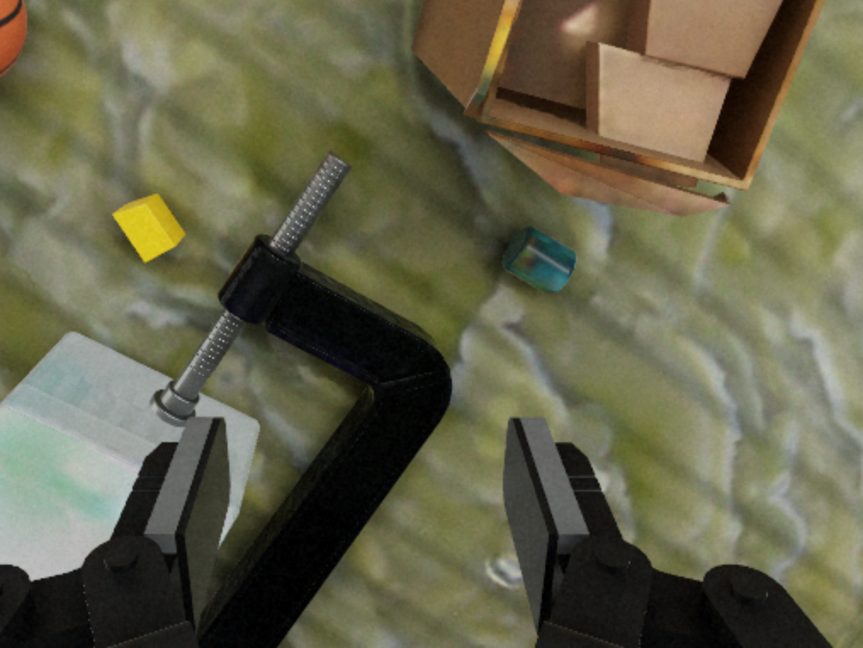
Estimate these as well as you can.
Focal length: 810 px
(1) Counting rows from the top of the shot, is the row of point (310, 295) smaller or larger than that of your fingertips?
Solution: Smaller.
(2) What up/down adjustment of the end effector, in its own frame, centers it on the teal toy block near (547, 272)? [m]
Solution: 0.049 m down.
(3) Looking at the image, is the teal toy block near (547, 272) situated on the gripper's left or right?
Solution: Right.
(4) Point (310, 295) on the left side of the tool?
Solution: Yes.
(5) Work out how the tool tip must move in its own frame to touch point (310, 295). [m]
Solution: 0.026 m left; 0.054 m down; 0.200 m forward.
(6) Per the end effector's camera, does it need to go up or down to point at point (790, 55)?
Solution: Up.
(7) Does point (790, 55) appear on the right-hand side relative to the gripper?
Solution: Yes.
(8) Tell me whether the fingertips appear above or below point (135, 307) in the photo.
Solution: Below.
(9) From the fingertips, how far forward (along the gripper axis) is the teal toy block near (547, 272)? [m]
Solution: 0.213 m.
